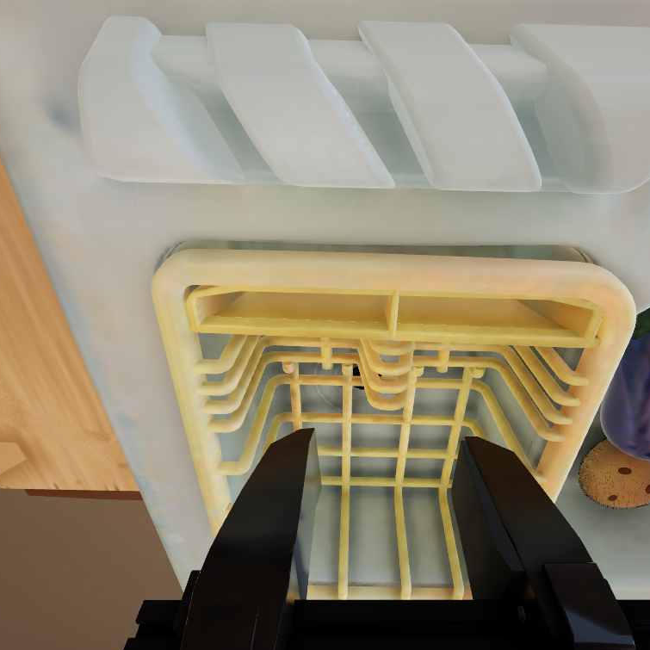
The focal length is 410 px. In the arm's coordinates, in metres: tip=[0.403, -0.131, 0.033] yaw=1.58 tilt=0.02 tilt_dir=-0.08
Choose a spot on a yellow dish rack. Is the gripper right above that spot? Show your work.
Yellow dish rack: pixel (462, 317)
Where the gripper would land: (381, 384)
Gap right in the image ≈ 0.024 m
Gap up in the image ≈ 0.026 m
Image right, in the arm's axes = (cos(yaw), sin(yaw)) = (cos(1.58), sin(1.58)) = (-0.009, 1.000)
Image up, in the arm's axes = (-sin(yaw), cos(yaw)) = (-1.000, -0.009)
Move = gap right × image right + gap up × image up = 0.024 × (-0.009, 1.000) + 0.026 × (-1.000, -0.009) = (-0.026, 0.024) m
Goal = tip + move = (0.403, -0.131) + (-0.026, 0.024) = (0.377, -0.107) m
Distance to move = √((-0.026)² + 0.024²) = 0.035 m
Lined up (within 0.02 m)? 0.035 ≥ 0.02, so no
